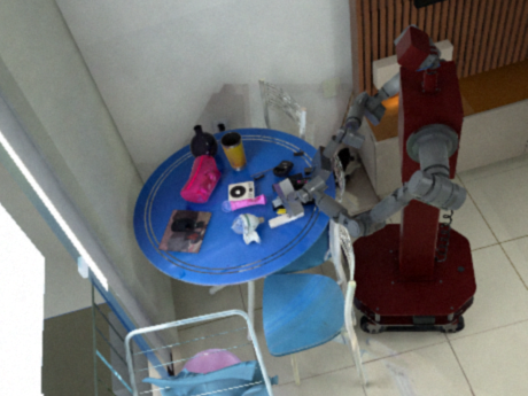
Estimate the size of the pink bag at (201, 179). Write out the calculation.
Physical size ≈ 21.6 cm
Endpoints: (192, 201), (212, 157)
Apparent size = √((212 - 192)² + (201 - 157)²) = 48 px
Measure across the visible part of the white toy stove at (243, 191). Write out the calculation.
Physical size ≈ 11.0 cm
Endpoints: (228, 191), (253, 191)
Apparent size = 253 - 228 = 25 px
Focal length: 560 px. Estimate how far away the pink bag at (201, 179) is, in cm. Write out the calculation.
Distance from the camera = focal length × physical size / apparent size = 560 × 21.6 / 48 = 252.0 cm
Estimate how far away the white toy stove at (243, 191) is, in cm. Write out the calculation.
Distance from the camera = focal length × physical size / apparent size = 560 × 11.0 / 25 = 246.4 cm
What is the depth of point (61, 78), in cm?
213.9
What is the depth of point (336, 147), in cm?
215.4
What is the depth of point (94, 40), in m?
2.552
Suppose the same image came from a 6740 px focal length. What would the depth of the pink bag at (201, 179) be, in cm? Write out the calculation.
Distance from the camera = focal length × physical size / apparent size = 6740 × 21.6 / 48 = 3033.0 cm
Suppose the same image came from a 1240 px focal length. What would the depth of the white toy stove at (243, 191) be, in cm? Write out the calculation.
Distance from the camera = focal length × physical size / apparent size = 1240 × 11.0 / 25 = 545.6 cm
